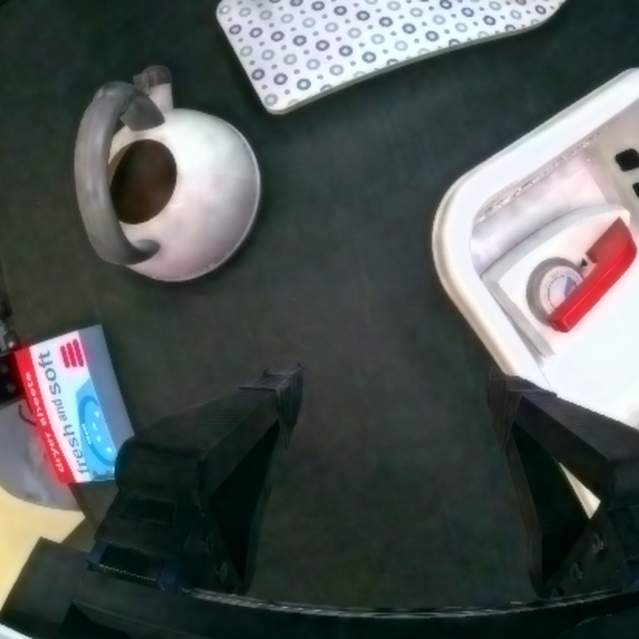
What is the depth value of the red handled toy iron seen at (533, 279) in millimeters? Return JSON.
Answer:
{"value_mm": 256}
am i left of the spot at pixel (497, 565)
Return JSON.
Answer:
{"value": true}
State the distance between the gripper fingertips and the white kettle seen at (144, 218). Give it in millimeters. Return JSON.
Answer:
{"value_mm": 242}
How far is the fingertip position from the white plastic basket seen at (638, 334) in millimeters? Return JSON.
Answer:
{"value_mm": 258}
How far from the tips of my gripper is the spot at pixel (413, 378) in millimeters? Return JSON.
Answer:
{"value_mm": 157}
